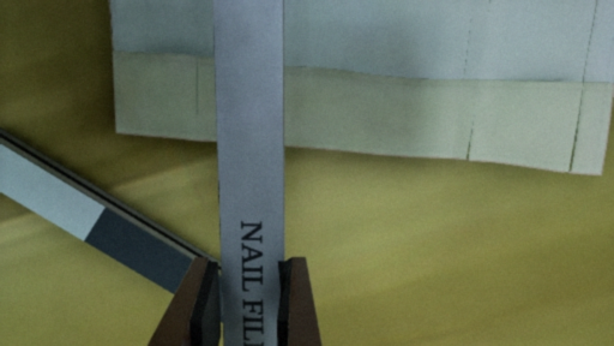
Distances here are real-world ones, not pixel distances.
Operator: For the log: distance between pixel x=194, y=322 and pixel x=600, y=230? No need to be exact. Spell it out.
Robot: eight inches
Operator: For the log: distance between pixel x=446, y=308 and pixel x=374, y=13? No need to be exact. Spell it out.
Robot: five inches
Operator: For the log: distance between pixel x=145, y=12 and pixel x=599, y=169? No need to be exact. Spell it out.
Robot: seven inches
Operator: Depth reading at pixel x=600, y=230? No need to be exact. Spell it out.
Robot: twelve inches
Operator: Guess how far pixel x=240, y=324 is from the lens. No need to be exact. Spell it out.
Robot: nine inches
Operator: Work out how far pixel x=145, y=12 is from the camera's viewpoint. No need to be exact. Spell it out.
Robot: eleven inches
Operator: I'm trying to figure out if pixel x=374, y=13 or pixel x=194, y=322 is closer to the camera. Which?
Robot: pixel x=194, y=322
